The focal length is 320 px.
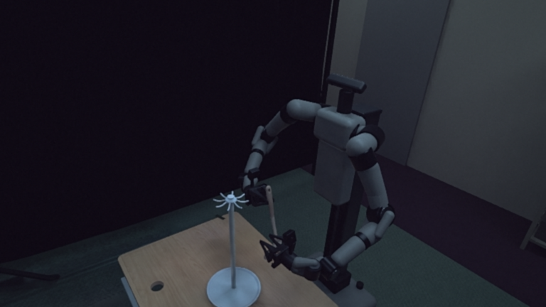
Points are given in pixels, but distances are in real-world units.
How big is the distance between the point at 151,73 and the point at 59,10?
20.83 inches

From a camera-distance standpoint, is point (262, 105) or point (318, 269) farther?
point (262, 105)

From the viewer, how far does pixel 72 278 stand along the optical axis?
1.991 meters

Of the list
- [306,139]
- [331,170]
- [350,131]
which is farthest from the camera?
[306,139]

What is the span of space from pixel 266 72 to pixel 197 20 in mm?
662

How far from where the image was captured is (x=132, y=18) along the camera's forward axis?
1.732 meters

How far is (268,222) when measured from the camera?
259.5cm

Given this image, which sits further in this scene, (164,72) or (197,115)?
(197,115)

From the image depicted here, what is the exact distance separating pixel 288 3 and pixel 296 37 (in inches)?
10.67

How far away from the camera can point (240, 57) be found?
7.425ft

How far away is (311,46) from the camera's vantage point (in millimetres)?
2629

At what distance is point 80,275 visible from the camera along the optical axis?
6.609 ft

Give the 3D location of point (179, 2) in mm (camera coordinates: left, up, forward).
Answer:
(546, 882, 1874)

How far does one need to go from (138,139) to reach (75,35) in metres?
0.677

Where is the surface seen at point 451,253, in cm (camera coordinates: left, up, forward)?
(-133.0, -74.6, 239.7)

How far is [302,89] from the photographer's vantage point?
8.960 feet

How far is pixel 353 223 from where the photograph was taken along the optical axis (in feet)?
5.321
